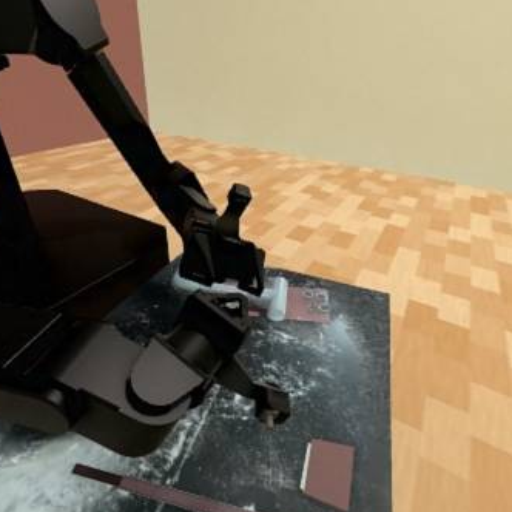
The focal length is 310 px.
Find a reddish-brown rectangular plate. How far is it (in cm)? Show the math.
Location: (333, 457)
Opposite edges: (323, 502), (334, 442)
Apparent size = sqrt((334 - 323)^2 + (502 - 442)^2) = 61 px
Real size ≈ 6.9 cm
Distance from the camera = focal length * real size / apparent size = 310 * 6.9 / 61 = 35.1 cm
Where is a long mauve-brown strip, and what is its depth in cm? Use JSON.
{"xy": [125, 485], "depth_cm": 34.8}
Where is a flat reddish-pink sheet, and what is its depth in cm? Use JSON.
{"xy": [292, 306], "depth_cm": 61.3}
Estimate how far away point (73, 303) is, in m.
0.583
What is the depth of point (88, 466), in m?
0.362
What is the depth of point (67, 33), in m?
0.529
